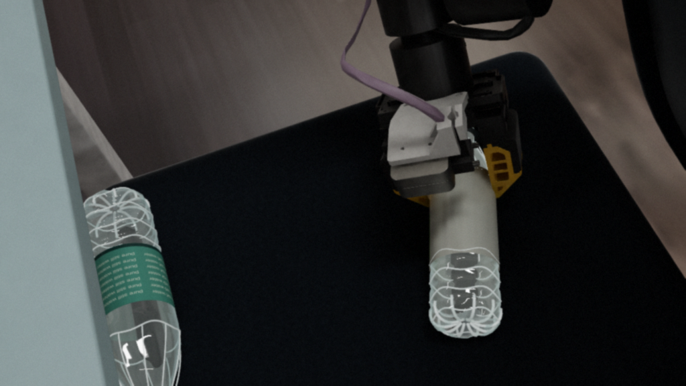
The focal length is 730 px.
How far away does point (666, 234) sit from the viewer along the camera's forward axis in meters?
1.093

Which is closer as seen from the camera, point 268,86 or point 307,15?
point 268,86

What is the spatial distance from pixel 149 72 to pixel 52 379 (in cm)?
122.4

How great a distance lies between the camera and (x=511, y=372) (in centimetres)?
54.4

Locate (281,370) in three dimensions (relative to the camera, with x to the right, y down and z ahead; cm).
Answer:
(-4.8, 14.0, 57.3)

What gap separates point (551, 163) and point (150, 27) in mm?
1113

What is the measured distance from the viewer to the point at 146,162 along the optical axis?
132.7 centimetres

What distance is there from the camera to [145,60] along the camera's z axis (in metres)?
1.476

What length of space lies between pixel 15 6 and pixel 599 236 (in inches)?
18.19

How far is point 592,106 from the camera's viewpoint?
1.244m

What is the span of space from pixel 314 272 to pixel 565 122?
26.6 cm

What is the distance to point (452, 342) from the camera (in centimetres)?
56.4

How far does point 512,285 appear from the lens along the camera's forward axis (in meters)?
0.583

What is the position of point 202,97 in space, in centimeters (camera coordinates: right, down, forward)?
(-26.9, -18.3, 139.5)

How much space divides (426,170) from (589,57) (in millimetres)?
917

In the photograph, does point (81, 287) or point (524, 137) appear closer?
point (81, 287)

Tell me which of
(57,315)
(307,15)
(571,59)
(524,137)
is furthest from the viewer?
(307,15)

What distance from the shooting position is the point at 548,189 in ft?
2.052

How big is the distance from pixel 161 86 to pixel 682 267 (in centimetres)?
98.1

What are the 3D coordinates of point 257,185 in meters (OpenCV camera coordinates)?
(-0.079, -0.007, 0.675)

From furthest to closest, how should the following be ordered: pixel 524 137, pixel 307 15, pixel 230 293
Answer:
1. pixel 307 15
2. pixel 524 137
3. pixel 230 293

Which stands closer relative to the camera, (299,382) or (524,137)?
(299,382)

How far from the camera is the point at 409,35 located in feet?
1.773
